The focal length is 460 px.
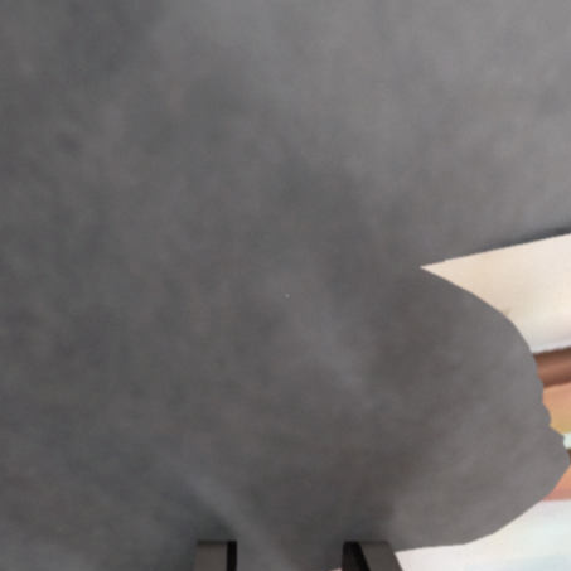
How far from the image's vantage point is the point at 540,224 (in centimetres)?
7.0

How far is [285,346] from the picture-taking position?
0.07m

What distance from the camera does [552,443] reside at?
3.34 inches

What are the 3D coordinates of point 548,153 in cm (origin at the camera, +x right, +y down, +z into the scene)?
(3.5, -1.8, 6.7)

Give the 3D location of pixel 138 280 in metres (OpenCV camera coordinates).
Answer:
(-0.020, -0.001, 0.061)

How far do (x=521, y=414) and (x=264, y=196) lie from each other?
5.7cm

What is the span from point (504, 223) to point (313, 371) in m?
0.03

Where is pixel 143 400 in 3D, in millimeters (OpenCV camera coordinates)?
(-21, 17, 67)

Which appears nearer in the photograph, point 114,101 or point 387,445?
point 114,101

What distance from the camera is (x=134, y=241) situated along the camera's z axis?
0.06m

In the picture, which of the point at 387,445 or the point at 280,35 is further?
the point at 387,445

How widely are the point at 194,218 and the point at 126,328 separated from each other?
0.02 meters

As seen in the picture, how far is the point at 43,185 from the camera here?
5.5 cm

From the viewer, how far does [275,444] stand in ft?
0.23

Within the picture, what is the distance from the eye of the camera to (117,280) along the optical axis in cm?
6.1

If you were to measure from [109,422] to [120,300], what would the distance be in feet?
0.07

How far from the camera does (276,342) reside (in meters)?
0.07

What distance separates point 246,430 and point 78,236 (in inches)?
1.46

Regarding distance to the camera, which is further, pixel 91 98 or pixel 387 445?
pixel 387 445

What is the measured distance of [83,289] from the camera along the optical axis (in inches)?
2.38
